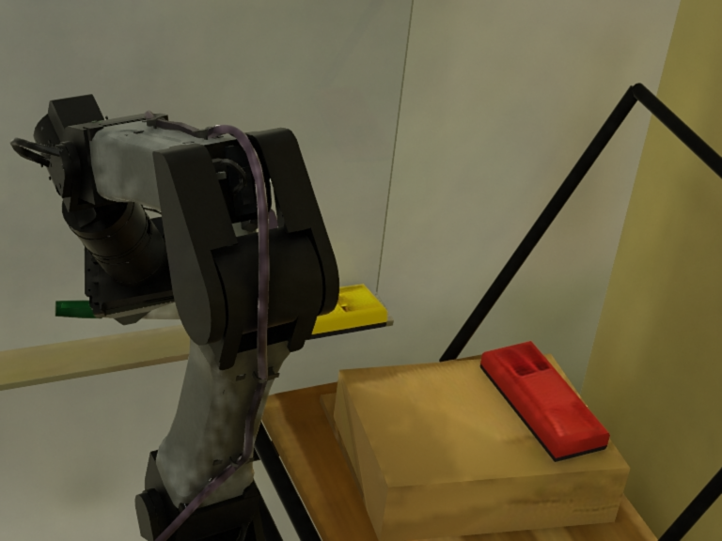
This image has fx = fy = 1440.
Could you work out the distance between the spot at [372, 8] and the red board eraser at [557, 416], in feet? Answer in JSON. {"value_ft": 1.4}
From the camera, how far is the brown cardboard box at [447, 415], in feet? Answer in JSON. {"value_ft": 4.5}
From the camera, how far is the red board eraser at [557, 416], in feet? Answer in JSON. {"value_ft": 4.4}
